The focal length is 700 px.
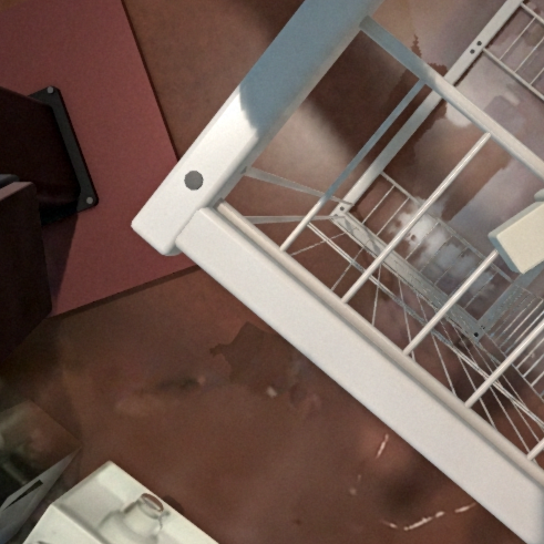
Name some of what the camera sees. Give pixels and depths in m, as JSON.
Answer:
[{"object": "small beige plastic connector", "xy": [525, 246], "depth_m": 0.215}]

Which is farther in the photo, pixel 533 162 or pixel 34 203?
pixel 533 162

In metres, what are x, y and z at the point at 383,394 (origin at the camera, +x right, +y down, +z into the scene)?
(0.038, 0.041, 0.235)

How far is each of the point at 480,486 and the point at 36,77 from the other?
1044 millimetres

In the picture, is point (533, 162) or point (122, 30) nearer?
point (533, 162)

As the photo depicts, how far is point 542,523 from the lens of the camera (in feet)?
0.759

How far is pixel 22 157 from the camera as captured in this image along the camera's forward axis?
0.940 meters

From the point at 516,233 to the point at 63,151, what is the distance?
37.82 inches

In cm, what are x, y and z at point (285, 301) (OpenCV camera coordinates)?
(0.4, 1.0, 23.6)

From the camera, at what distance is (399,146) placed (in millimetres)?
1028

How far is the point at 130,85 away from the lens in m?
1.081

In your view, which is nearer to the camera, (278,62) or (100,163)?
(278,62)

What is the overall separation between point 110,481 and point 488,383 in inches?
37.77

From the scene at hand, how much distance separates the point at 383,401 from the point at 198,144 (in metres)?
0.106

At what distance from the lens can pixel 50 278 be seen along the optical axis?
1120 millimetres

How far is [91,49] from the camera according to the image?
1.088 metres

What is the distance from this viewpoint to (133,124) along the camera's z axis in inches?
42.65

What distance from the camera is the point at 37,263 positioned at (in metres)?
0.108
